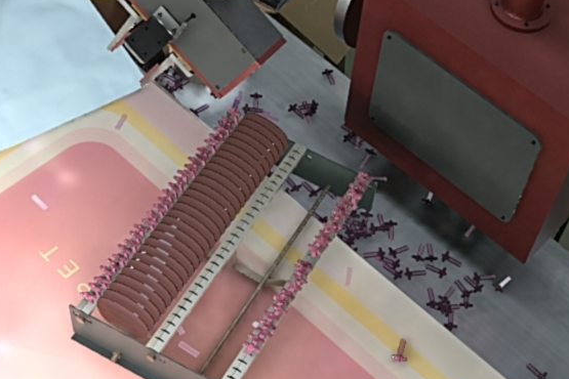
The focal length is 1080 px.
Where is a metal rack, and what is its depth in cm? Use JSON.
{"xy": [106, 337], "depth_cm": 110.9}
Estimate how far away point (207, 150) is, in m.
1.210
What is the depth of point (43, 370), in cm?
111.2
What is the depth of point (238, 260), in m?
1.219
